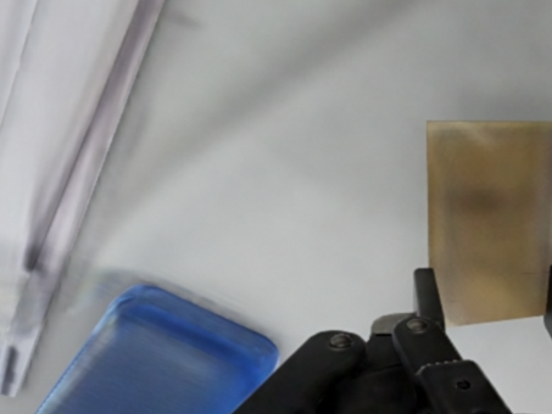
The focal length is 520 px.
(1) Depth reading at the surface at (431, 335)?
Solution: 11 centimetres
(2) Depth reading at the tan rectangular card located at (500, 242)?
Solution: 15 centimetres
(3) Depth reading at the surface at (33, 246)?
Solution: 24 centimetres
(4) Depth reading at the surface at (51, 136)?
Solution: 22 centimetres
